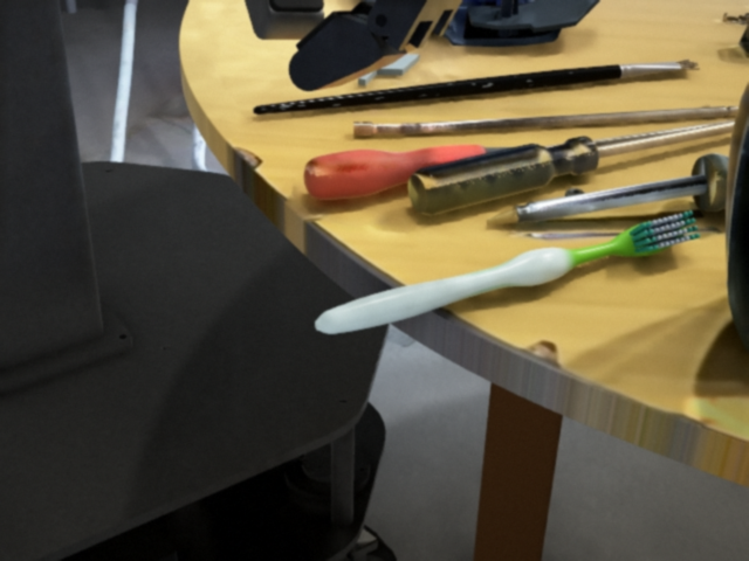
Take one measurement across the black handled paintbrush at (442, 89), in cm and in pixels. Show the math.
True size ≈ 24.8 cm
Endpoints: (252, 110), (697, 63)
Size in pixels = √((697 - 252)² + (110 - 63)²) = 447 px
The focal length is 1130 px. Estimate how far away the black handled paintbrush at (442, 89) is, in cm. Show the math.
Depth = focal length × true size / size in pixels = 1130 × 24.8 / 447 = 62.7 cm
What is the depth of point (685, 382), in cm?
39.6
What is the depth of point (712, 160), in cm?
48.1
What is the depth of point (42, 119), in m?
0.88
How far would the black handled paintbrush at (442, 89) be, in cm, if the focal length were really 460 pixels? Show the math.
Depth = focal length × true size / size in pixels = 460 × 24.8 / 447 = 25.5 cm
